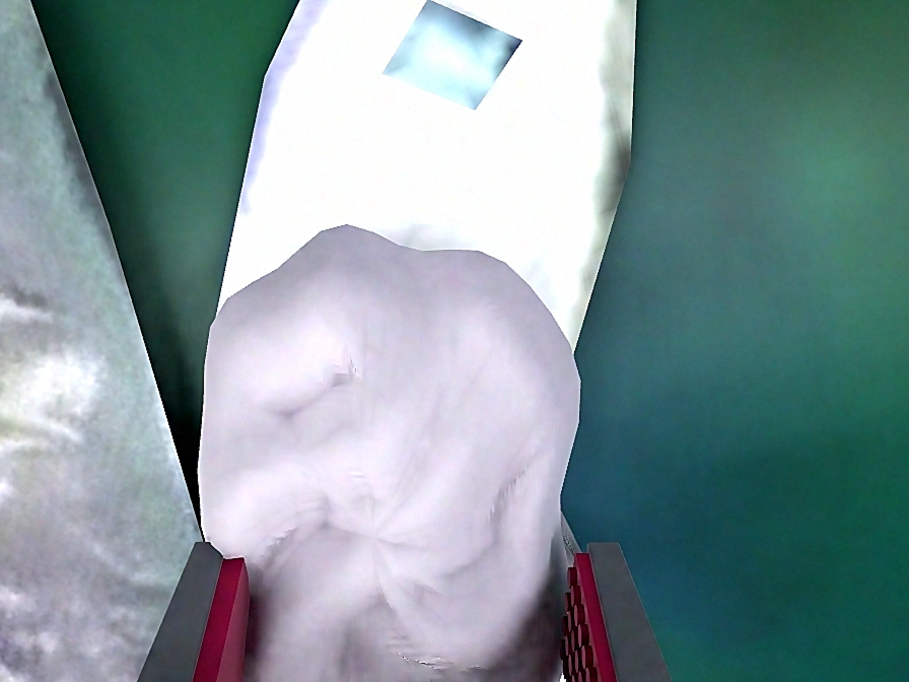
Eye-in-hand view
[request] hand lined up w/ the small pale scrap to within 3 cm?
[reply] no
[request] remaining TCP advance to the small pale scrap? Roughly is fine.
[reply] 6 cm
